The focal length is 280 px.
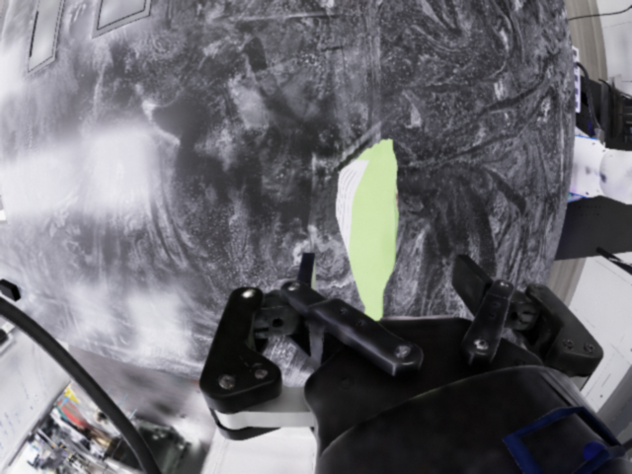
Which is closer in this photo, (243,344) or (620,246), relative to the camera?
(243,344)

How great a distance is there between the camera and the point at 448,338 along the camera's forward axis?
0.284 ft

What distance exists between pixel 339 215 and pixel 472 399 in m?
0.27

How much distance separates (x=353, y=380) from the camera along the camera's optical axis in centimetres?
7.2

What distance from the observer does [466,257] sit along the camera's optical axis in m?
0.15

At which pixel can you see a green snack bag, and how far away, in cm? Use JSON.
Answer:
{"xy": [372, 243], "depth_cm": 21.5}

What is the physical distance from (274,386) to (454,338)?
6.3 cm

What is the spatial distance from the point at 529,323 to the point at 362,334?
9.7 centimetres

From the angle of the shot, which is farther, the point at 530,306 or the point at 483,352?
the point at 530,306

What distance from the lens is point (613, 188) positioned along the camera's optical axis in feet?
1.09

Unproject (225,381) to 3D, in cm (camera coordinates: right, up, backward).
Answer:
(-2.5, -4.0, -6.8)

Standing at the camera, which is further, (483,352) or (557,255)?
(557,255)

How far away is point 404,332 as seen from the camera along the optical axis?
0.09 meters

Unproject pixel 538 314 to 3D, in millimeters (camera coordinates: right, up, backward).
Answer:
(113, -39, -106)

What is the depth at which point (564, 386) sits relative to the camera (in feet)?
0.11

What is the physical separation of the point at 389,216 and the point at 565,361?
5.56 inches

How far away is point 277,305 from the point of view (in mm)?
116

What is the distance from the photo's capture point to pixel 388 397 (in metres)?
0.07
